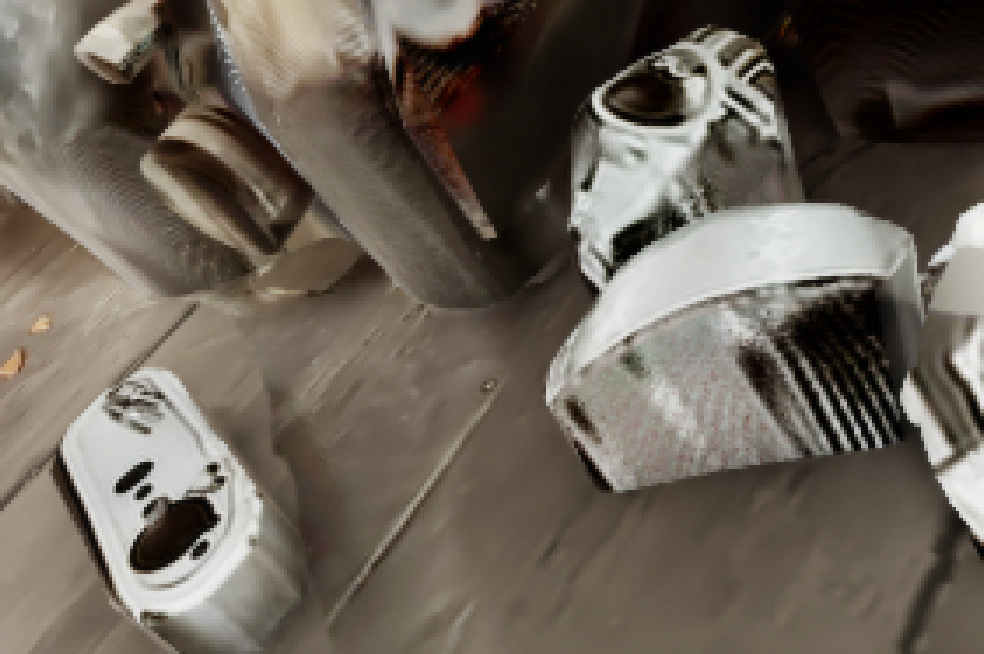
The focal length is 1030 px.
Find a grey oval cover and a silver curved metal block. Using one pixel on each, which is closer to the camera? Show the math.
Grey oval cover: pixel (152, 484), depth: about 31.9 cm
Silver curved metal block: pixel (810, 330), depth: about 22.8 cm
Comparison: 22.8 < 31.9
Closer: silver curved metal block
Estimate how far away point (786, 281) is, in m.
0.225
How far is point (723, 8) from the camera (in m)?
0.390
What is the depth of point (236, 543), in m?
0.282
